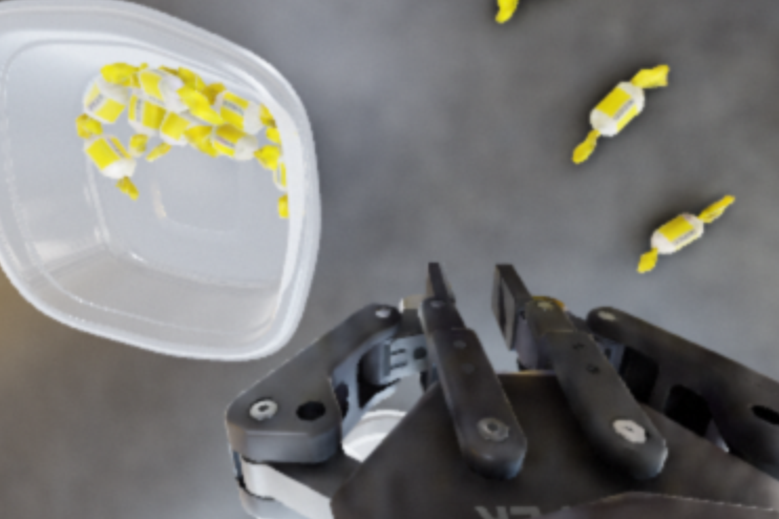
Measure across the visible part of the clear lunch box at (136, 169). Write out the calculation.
Actual size ≈ 17.3 cm
Opposite edges: (123, 342), (149, 8)
Size in pixels = √((149 − 123)² + (342 − 8)²) = 335 px
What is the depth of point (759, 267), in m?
0.244
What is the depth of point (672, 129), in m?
0.216
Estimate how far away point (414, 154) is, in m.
0.231
